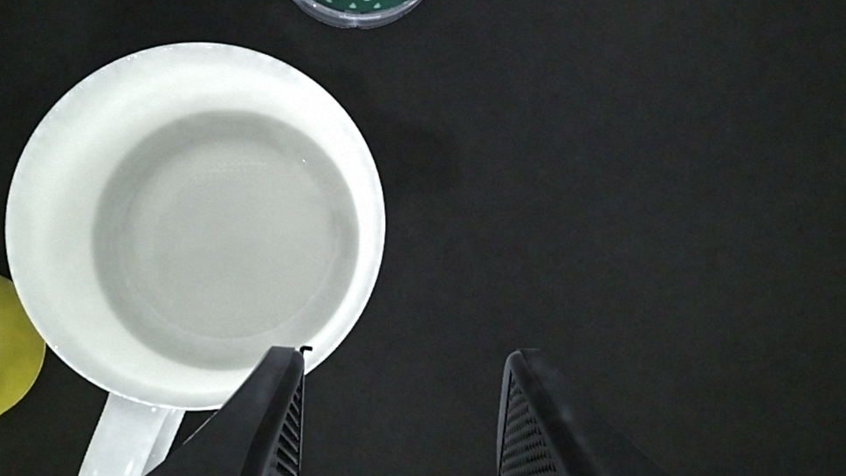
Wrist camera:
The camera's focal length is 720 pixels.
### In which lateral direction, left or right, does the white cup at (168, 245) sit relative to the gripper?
Left.

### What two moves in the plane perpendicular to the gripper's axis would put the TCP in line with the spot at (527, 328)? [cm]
4.6 cm right / 6.0 cm down.

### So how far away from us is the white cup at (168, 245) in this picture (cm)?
24.0 cm.

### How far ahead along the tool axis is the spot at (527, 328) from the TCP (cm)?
12.5 cm.

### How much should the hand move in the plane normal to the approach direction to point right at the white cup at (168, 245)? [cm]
7.7 cm left / 2.3 cm down.

